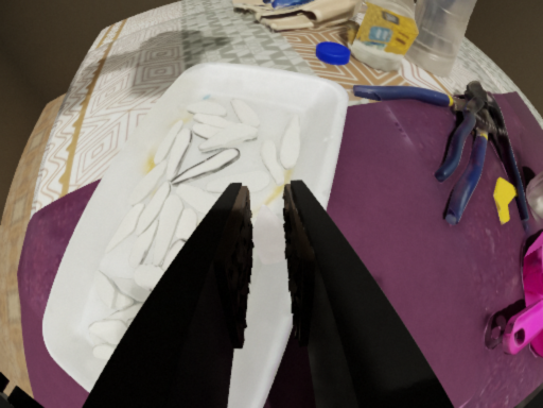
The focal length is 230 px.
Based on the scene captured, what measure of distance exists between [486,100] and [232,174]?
0.305 metres

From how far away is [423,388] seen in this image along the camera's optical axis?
0.013 metres

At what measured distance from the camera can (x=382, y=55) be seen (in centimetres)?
21.6

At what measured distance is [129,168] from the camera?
0.154m

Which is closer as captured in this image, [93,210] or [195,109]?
[93,210]

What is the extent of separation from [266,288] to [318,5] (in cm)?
38.3

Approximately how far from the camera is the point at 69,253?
0.117m

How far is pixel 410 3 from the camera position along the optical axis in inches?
7.15

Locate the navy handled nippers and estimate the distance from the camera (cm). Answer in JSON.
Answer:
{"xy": [503, 134], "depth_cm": 16.6}

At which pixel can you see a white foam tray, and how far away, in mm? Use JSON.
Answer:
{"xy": [103, 220], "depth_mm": 137}

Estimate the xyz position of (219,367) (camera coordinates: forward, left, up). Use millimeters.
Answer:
(32, 9, -27)

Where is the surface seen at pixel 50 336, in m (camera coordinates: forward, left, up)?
(0.091, 0.152, -0.091)

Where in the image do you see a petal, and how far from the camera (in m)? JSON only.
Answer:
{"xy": [147, 220], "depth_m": 0.143}

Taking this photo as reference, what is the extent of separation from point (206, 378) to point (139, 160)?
173 millimetres

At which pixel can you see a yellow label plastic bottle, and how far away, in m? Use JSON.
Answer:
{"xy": [387, 31], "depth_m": 0.181}

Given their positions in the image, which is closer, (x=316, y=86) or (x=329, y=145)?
(x=329, y=145)

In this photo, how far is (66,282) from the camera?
11.1 cm

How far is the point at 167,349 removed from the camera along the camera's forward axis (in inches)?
0.76

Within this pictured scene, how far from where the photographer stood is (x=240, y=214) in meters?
0.056

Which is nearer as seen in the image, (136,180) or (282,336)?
(282,336)

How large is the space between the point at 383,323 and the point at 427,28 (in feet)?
1.265
